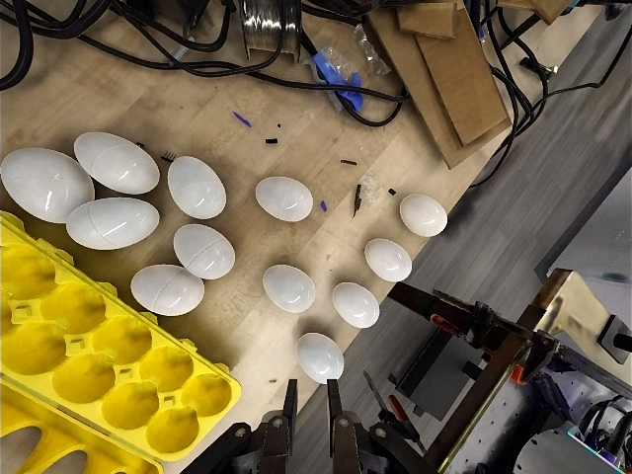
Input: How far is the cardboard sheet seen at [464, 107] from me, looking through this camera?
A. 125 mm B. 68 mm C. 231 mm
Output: C
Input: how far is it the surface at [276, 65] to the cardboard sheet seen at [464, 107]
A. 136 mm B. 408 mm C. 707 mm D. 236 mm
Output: D
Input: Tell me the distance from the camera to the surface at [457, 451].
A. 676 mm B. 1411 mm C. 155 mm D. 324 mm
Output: D
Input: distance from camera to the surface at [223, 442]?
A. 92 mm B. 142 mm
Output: A
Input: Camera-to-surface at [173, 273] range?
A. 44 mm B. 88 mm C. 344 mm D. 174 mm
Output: D
